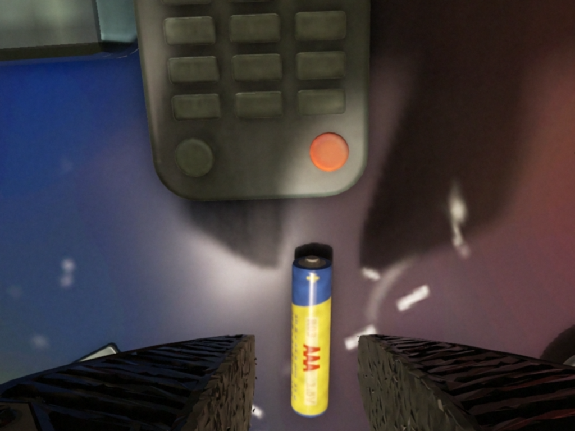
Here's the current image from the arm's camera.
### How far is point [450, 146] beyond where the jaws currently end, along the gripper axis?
Point [450, 146]: 2.5 cm.

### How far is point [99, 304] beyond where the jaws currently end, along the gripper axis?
Point [99, 304]: 3.3 cm.

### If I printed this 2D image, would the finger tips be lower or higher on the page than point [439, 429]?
The finger tips are higher in the 2D image.

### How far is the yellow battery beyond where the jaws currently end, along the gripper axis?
The yellow battery: 2.6 cm.

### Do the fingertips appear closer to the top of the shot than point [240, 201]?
No.

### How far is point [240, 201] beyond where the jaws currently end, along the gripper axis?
Point [240, 201]: 2.8 cm.

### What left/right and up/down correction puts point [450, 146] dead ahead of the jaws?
I'd say 3.7 cm to the right and 4.6 cm up.

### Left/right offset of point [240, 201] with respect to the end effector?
Best guess: 1.6 cm to the left.

